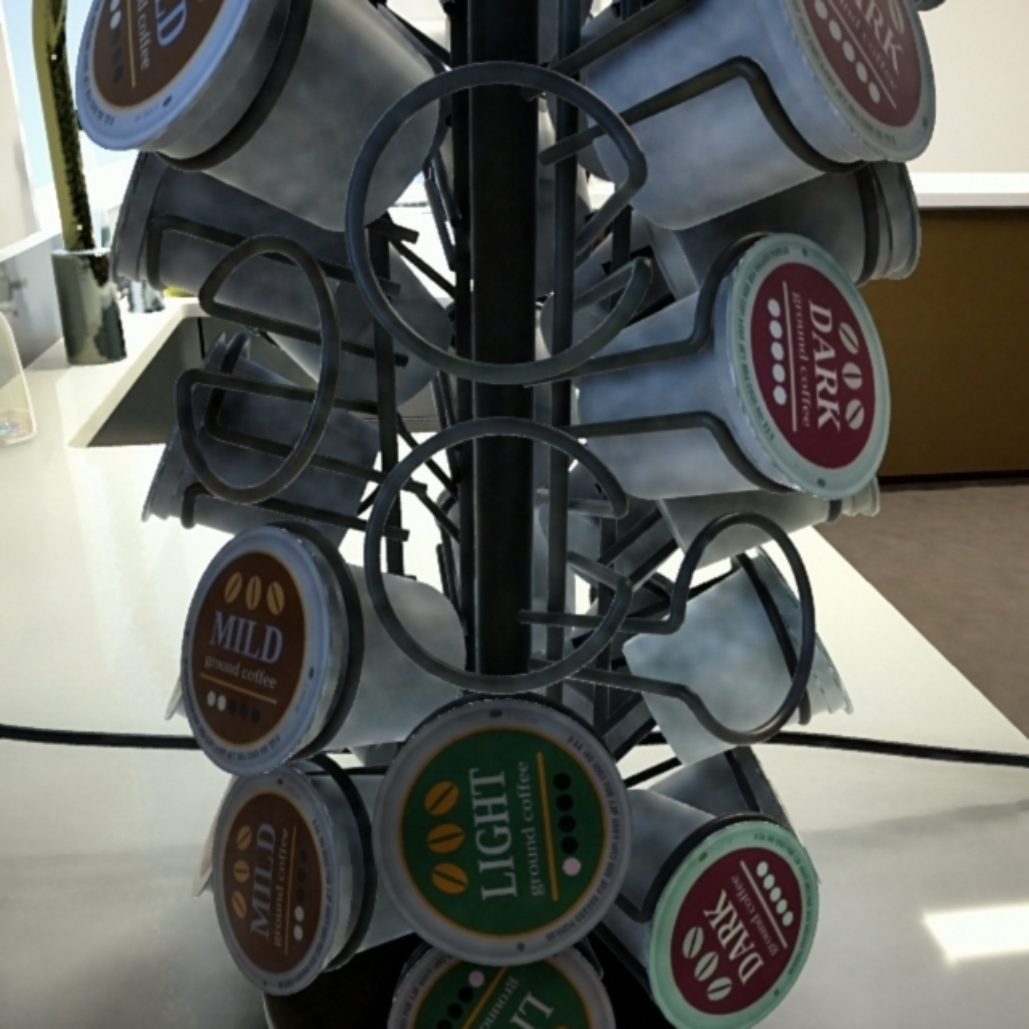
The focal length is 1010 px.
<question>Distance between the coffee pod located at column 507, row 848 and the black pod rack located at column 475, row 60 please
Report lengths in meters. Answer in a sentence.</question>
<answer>They're about 0.160 m apart.</answer>
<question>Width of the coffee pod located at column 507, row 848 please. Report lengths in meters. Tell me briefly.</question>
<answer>Approximately 0.051 m.</answer>
